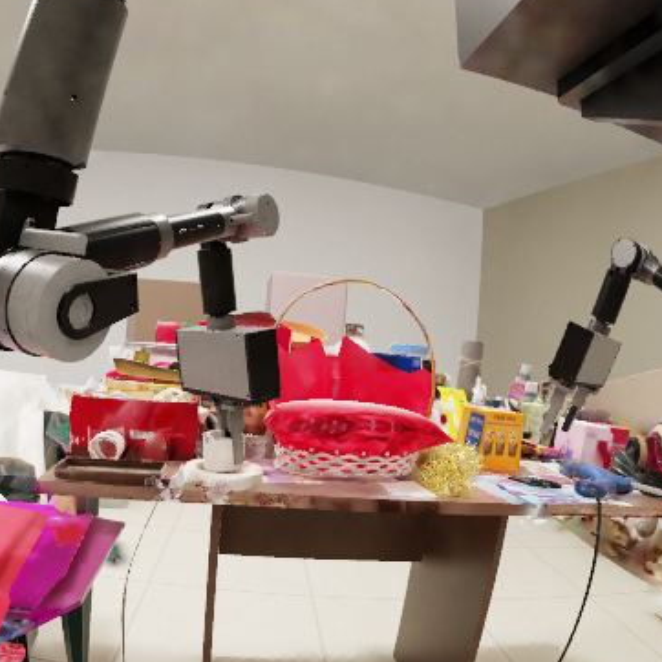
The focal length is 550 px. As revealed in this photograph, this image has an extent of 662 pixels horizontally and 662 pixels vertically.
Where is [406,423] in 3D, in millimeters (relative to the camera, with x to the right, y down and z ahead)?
(110, 130, 775)

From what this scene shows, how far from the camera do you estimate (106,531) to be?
1004 mm

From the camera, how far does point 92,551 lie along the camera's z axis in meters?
0.889

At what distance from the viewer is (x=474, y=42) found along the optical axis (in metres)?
0.340

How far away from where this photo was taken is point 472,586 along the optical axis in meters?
1.073

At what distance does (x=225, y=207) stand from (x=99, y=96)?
296mm

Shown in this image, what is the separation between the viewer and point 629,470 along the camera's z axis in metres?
0.948

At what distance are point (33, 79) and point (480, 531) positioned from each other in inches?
44.10

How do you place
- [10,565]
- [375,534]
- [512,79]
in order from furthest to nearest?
[375,534], [10,565], [512,79]

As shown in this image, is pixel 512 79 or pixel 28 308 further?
pixel 512 79

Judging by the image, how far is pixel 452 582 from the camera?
3.841 ft

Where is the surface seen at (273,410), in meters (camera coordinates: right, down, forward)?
(-0.083, 0.114, 0.779)

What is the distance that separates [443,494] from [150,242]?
1.656ft

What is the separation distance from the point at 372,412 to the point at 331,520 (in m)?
0.665

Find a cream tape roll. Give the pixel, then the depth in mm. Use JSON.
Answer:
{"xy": [236, 480], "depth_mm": 650}

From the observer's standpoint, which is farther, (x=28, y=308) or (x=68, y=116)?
(x=68, y=116)

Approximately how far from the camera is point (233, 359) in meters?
0.620

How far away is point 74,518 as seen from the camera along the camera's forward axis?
0.987 meters
